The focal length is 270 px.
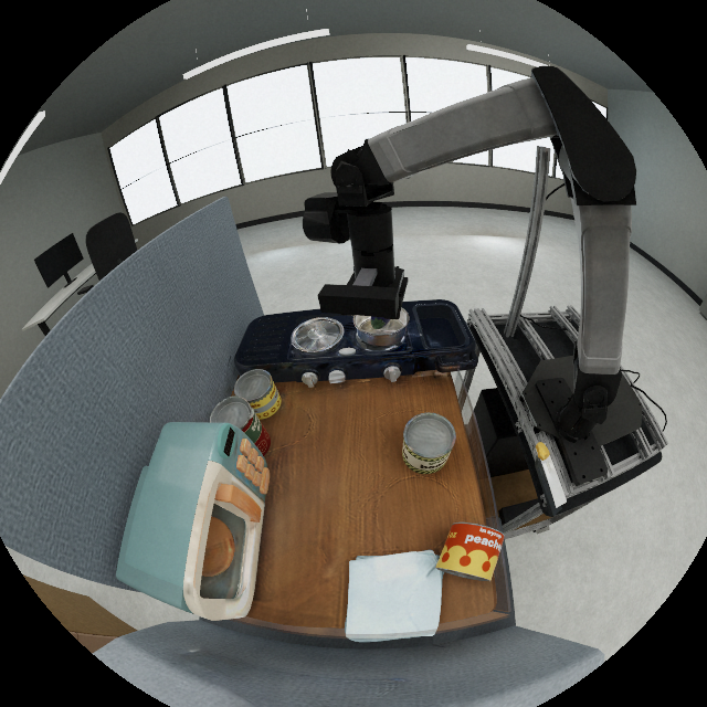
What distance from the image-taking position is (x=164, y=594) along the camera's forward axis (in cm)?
13.1

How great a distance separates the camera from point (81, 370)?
175 mm

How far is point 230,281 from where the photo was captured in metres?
0.527

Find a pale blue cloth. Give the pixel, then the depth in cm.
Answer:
[396,588], 23.0 cm

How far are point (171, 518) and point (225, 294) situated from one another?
433mm

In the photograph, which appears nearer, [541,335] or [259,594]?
[259,594]

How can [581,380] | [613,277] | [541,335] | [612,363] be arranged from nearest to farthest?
1. [613,277]
2. [612,363]
3. [581,380]
4. [541,335]

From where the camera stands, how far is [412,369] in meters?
0.470

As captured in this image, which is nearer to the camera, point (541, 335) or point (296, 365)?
point (296, 365)

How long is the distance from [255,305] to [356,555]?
0.594 m

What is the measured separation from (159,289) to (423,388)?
44.1 centimetres

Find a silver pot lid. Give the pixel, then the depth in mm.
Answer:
(323, 331), 505 mm

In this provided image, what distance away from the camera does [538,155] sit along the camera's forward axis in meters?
0.314

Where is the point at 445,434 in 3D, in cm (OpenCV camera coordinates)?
(12.0, 10.6, 33.3)

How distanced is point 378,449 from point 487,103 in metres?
0.435

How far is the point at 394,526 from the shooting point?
29.5 centimetres

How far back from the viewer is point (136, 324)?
0.863ft

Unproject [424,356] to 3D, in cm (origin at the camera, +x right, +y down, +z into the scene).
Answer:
(12.1, 0.5, 45.7)

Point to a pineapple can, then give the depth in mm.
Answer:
[272,400], 429 mm

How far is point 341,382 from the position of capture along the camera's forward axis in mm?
484
